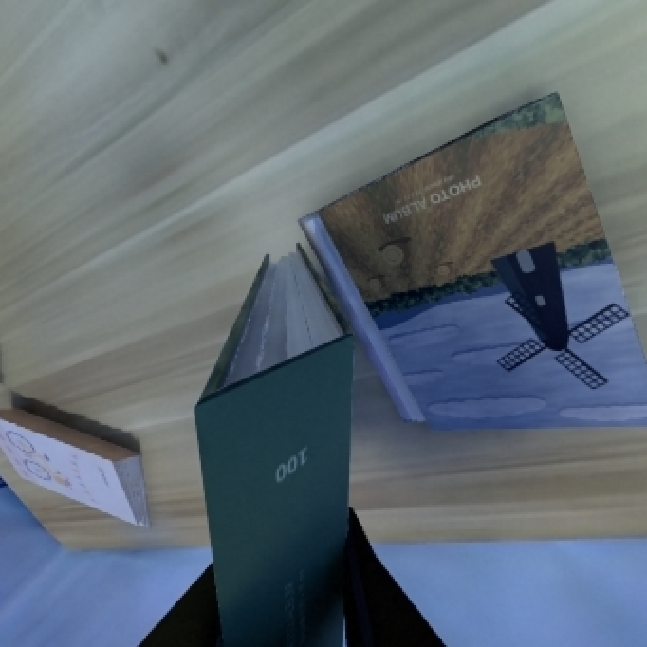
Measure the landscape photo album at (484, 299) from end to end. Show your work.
Real span ≈ 15.4 cm
Opposite edges: (361, 341), (612, 257)
Span in the image = √((612 − 361)² + (341 − 257)²) = 265 px
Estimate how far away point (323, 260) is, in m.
0.268
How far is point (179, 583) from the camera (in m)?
0.439
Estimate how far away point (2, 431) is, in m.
0.433
